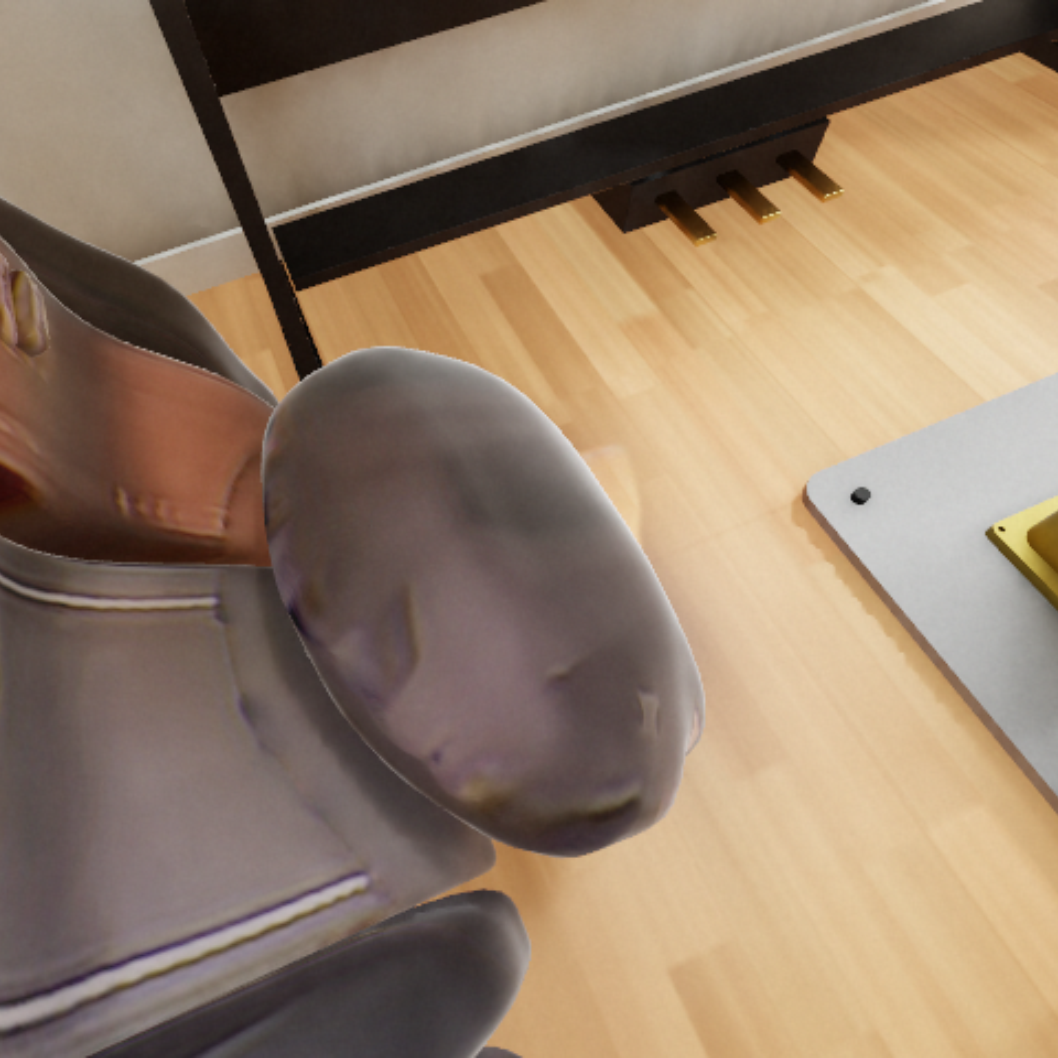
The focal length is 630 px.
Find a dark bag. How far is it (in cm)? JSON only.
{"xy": [472, 574], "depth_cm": 27.0}
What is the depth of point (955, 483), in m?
0.661
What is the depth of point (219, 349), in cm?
51.2
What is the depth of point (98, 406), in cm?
32.7
